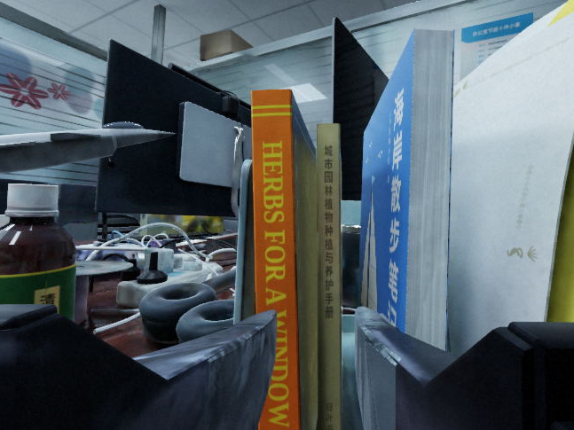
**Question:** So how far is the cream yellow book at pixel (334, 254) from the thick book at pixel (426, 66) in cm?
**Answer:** 10.0 cm

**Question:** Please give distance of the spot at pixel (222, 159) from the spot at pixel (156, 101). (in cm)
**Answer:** 23.7 cm

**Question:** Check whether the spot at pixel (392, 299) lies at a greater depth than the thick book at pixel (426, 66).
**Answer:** yes

